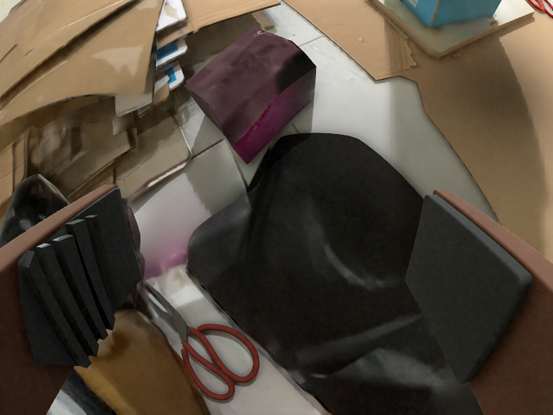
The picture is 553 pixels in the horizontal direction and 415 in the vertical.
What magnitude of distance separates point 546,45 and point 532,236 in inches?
17.57

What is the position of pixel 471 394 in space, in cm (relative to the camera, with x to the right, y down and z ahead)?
(25.6, 24.5, 25.2)

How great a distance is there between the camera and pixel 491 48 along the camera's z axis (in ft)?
1.166

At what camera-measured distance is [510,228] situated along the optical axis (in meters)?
0.306

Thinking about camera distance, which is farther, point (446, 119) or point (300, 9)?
point (300, 9)

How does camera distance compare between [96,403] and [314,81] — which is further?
[314,81]

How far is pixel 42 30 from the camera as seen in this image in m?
0.359

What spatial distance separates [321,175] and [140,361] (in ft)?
1.028

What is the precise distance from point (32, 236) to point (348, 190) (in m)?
0.320

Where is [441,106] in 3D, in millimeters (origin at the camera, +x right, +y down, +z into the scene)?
(244, -149, 352)

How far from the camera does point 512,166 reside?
1.048ft

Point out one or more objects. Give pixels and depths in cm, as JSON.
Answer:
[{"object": "dark purple box", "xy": [250, 112], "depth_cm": 31.3}, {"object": "flat board", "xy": [447, 40], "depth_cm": 35.1}, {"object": "red-handled scissors", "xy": [179, 320], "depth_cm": 34.9}]

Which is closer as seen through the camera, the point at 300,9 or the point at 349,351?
the point at 349,351

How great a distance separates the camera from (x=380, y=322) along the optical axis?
0.301 metres

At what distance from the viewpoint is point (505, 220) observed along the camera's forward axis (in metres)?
0.310

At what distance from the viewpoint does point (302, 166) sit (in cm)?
34.3

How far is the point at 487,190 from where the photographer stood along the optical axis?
12.64 inches

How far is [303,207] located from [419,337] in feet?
0.693
